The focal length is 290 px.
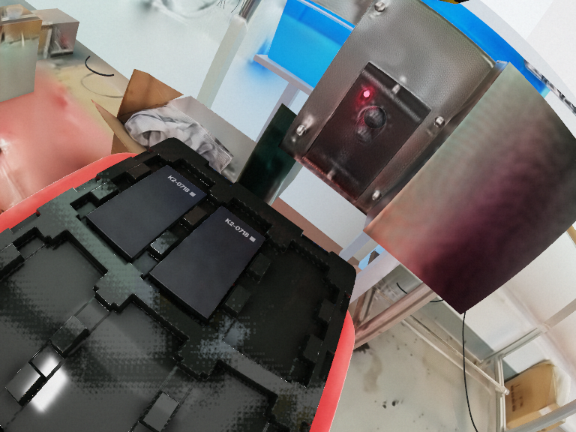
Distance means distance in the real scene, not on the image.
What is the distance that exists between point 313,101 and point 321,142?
3.4 centimetres

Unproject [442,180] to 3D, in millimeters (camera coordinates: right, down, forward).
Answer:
(105, -24, 179)

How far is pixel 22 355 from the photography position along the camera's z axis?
0.296 feet

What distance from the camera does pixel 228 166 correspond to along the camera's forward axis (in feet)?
2.732

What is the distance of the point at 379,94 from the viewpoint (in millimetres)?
201

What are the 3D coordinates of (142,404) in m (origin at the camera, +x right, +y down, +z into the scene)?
(-0.071, 0.092, 0.111)

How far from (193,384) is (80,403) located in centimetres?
6.1

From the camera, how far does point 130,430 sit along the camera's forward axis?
0.099 meters

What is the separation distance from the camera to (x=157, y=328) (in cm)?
14.4

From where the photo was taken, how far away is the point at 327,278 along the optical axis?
235 mm

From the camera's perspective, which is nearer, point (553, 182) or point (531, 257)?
point (553, 182)

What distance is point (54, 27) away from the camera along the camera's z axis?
0.970 meters

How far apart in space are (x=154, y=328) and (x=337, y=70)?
0.712 ft

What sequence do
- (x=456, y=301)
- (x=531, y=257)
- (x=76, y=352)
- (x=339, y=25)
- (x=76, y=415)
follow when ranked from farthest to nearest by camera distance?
1. (x=339, y=25)
2. (x=456, y=301)
3. (x=531, y=257)
4. (x=76, y=352)
5. (x=76, y=415)

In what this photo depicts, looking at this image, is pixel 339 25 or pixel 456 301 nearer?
pixel 456 301

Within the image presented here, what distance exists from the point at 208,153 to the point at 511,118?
58.8 centimetres

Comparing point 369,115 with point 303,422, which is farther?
point 369,115

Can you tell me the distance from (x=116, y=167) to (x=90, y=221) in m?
0.055

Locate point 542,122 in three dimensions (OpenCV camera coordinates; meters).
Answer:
(0.163, -0.060, 0.132)

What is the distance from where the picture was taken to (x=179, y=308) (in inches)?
6.29

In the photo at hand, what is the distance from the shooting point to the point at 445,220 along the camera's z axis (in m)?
0.190

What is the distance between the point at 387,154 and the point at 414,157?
0.022 meters

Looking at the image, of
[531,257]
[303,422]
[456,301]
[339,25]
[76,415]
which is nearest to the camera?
[76,415]
